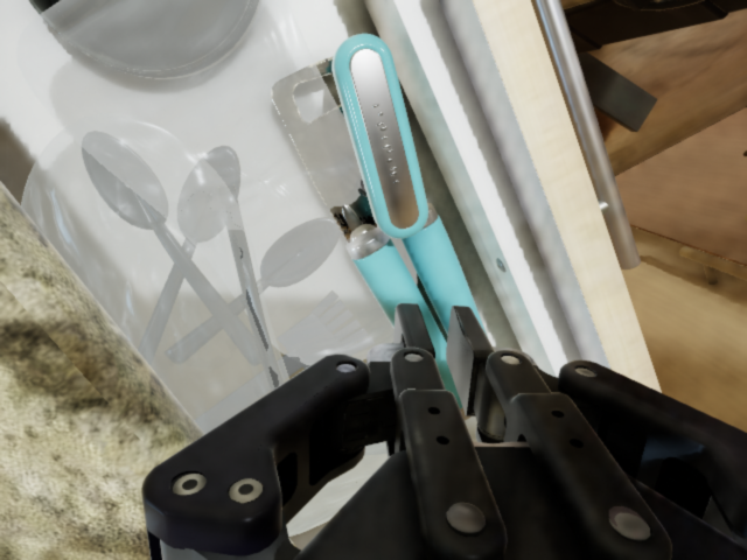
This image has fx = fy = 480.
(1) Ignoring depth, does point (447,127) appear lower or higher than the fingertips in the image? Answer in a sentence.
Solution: Point (447,127) is higher in the image.
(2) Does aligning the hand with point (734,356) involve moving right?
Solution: yep
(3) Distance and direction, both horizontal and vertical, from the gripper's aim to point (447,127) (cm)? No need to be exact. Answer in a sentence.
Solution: For a straight-on approach to point (447,127), shift the end effector 1 cm right and 7 cm up.
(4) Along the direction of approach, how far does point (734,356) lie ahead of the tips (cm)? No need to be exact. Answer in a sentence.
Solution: The remaining forward travel before the fingers are even with point (734,356) is 23 cm.
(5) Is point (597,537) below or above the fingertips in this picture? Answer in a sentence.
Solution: Point (597,537) appears below the fingertips in the picture.
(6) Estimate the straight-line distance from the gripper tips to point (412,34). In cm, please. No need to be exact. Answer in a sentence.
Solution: The straight-line distance between the gripper tips and point (412,34) is 11 cm.
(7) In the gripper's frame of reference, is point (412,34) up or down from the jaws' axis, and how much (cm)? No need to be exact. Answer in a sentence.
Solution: The TCP, moving up or down in the gripper frame to center on point (412,34), needs to go 10 cm up.
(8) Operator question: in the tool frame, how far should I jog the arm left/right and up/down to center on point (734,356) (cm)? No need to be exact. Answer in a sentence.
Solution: In the gripper's own frame, pointing the fingers straight at point (734,356) calls for a shift of 33 cm right and 15 cm down.
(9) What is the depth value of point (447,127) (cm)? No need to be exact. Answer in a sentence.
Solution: Relative to the camera, point (447,127) sits at a depth of 20 cm.
